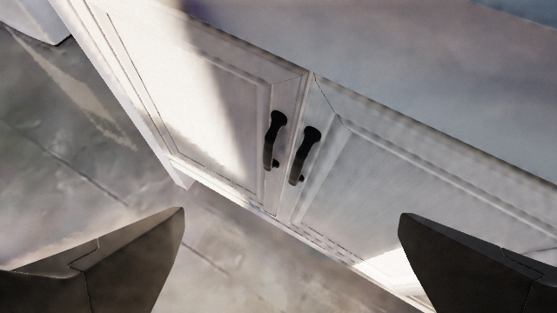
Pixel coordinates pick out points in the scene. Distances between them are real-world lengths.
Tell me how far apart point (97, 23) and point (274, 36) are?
24.7 cm

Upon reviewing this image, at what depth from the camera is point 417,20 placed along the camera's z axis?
148 millimetres

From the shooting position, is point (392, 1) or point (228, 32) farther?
point (228, 32)

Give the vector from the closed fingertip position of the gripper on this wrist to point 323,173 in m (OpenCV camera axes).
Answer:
(0.048, -0.006, 0.227)

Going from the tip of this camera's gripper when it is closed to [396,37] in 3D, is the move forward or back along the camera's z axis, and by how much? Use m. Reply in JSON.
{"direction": "forward", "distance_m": 0.049}

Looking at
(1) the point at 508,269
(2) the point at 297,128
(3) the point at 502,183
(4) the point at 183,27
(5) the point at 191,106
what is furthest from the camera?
(5) the point at 191,106

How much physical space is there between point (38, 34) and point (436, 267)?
4.678 feet

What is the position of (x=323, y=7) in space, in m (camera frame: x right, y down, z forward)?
(0.027, -0.090, 0.169)

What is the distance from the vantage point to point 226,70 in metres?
0.282

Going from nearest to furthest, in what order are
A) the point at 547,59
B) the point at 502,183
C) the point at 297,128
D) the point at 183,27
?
the point at 547,59 → the point at 502,183 → the point at 183,27 → the point at 297,128

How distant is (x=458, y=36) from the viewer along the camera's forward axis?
5.65 inches

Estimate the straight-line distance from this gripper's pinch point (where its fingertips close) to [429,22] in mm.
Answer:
125

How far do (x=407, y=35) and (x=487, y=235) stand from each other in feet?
0.728

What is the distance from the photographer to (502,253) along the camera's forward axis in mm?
74

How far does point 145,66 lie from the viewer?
14.38 inches

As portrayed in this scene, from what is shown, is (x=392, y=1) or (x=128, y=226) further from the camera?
(x=392, y=1)

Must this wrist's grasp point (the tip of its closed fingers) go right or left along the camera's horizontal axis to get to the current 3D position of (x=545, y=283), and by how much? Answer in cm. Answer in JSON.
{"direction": "right", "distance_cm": 5.0}

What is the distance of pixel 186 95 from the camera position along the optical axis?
14.66 inches

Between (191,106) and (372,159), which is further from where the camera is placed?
(191,106)

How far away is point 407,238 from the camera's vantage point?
4.12 inches

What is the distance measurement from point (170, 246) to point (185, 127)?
39.8 centimetres

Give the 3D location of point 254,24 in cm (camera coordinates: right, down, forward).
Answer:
(-1.8, -9.8, 20.8)

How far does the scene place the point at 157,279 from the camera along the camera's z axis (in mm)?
88

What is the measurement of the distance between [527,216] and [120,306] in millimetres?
270

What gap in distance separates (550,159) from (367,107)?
0.113 meters

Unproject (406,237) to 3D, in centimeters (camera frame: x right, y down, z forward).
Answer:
(4.8, 3.1, 10.5)

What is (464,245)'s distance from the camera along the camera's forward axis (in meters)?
0.079
